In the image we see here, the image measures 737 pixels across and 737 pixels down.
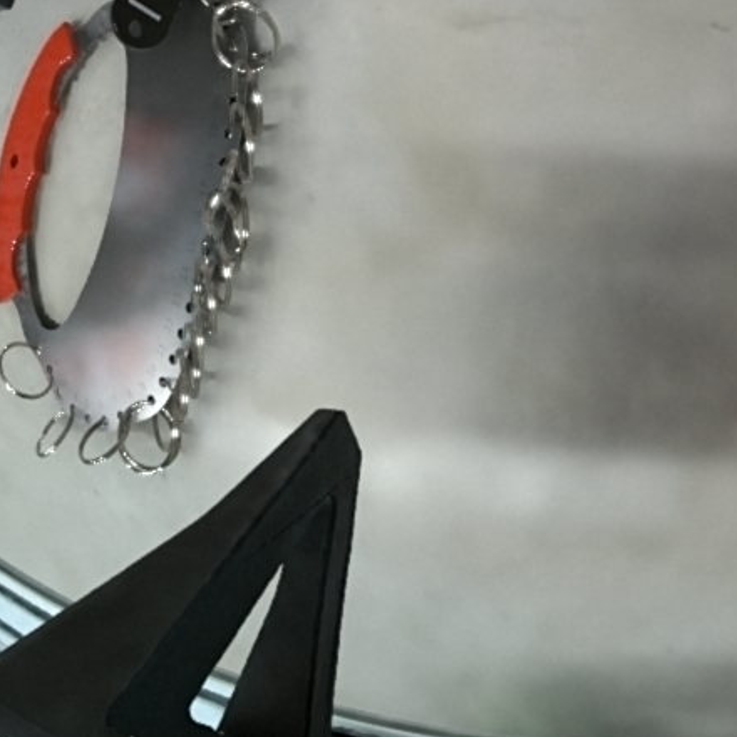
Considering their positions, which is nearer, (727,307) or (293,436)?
(293,436)

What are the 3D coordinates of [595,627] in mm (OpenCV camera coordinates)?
(67, 89, 180)

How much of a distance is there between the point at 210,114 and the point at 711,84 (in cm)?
15.6

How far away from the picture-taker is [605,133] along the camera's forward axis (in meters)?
0.148

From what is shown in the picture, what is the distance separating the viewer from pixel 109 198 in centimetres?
20.7

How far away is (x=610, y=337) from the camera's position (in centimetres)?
15.9

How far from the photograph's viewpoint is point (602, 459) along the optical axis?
0.167 metres

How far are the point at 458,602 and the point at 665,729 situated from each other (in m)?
0.095

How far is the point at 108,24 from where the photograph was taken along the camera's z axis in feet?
0.629

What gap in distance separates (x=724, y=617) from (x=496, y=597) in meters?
0.076

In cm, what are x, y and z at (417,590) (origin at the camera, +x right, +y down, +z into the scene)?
(1.2, 7.5, 19.6)

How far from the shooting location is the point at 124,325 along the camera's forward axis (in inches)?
8.15

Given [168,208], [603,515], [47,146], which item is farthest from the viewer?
[47,146]

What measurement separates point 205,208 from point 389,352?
7.3cm

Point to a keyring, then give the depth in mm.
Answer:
[168,252], 195 mm

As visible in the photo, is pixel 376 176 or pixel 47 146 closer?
pixel 376 176

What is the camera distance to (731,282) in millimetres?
144

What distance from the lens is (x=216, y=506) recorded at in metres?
0.086
